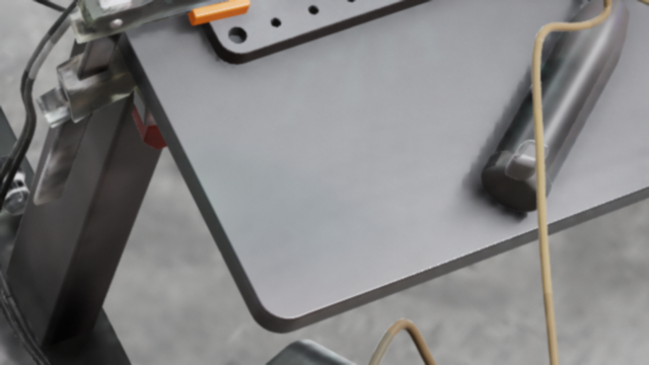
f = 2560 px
Query: In this picture, how far from the camera is point (243, 312)? Reply in plain English.
Result: About 2.32 m from the camera.
Query: How far does point (632, 28) lie from the point of view of this shot? Reply in plain English.
Result: Maybe 1.58 m.
Query: From this vantage point, how far off is point (646, 294)? Reply in plain English.
Result: Estimated at 2.42 m.
Query: please estimate depth for point (592, 183)
Reply in plain English.
Result: 1.52 m.
Query: Straight-line distance, point (592, 183) to point (646, 294)? Reply in plain English.
Result: About 0.92 m, straight-line.
Query: depth from camera for point (380, 24)
Reply in plain English.
Result: That's 1.54 m.
Query: Estimate the camera's range to point (606, 138). Reply in plain English.
Result: Looks like 1.54 m.
Query: Point (280, 306) — depth? Reply in plain English.
Result: Approximately 1.44 m.
